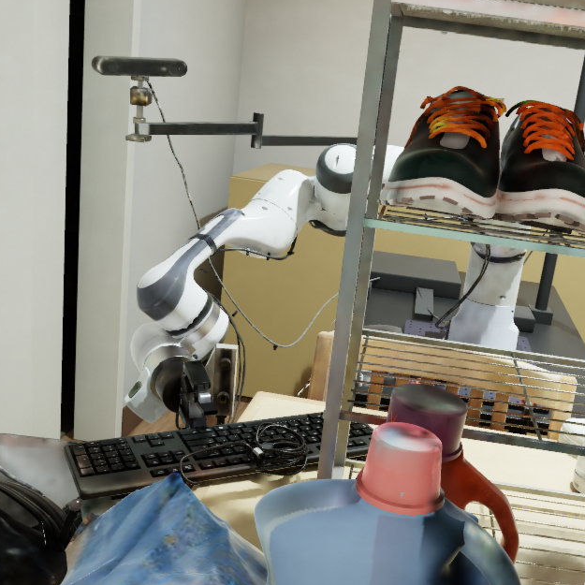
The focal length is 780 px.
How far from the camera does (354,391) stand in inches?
32.72

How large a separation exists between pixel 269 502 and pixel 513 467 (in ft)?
2.344

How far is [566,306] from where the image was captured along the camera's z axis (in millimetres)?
2741

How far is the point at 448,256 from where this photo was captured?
9.178 ft

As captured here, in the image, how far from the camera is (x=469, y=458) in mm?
1197

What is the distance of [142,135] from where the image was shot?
1511 millimetres

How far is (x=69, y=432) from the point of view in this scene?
2.760 metres

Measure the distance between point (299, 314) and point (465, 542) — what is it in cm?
243.5

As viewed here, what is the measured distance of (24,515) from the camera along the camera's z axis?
108.0 cm

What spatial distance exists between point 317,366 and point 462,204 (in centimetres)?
74.7

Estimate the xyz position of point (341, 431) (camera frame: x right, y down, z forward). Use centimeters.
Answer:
(7.0, 19.4, 107.8)

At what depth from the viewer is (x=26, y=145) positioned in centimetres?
225.2

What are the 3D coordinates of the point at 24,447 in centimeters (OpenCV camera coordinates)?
(-36.9, 21.8, 112.0)
